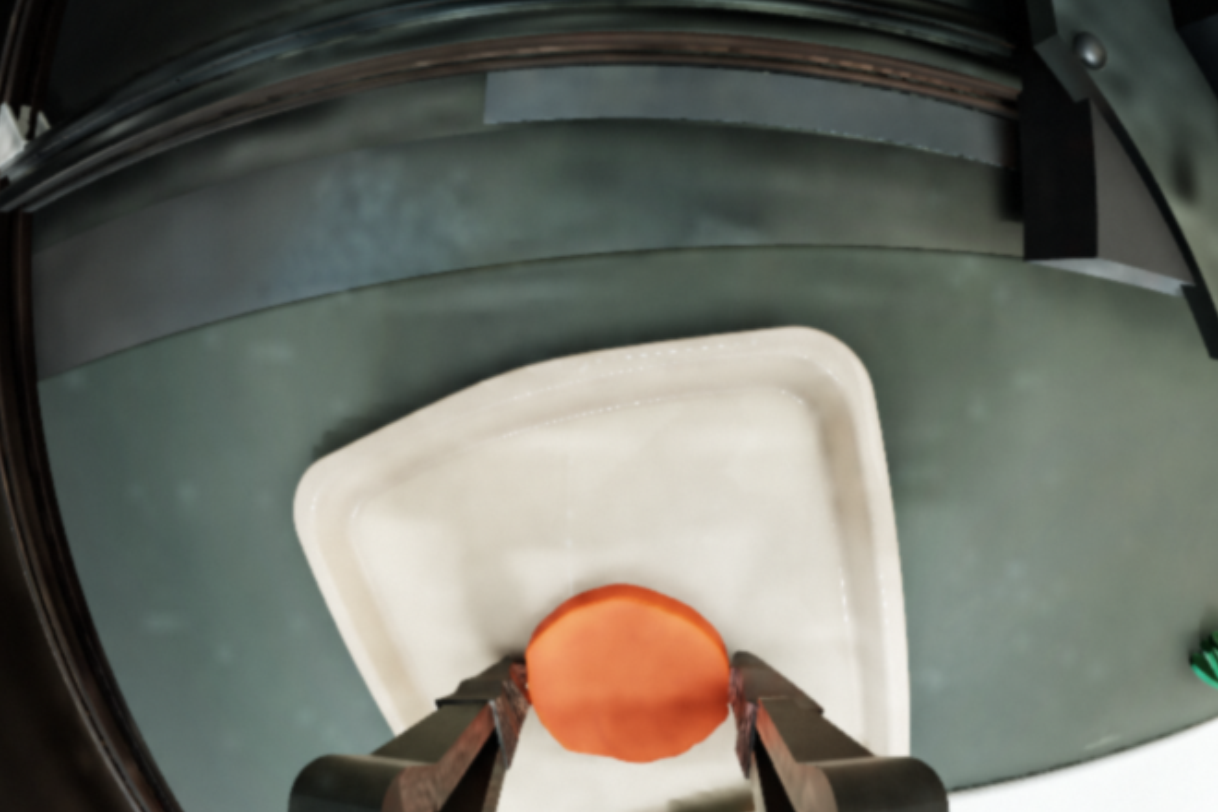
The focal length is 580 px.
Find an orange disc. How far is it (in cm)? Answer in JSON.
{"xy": [668, 659], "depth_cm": 14.4}
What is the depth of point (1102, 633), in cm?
15.9
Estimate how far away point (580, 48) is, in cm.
11.0
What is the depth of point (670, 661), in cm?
14.4
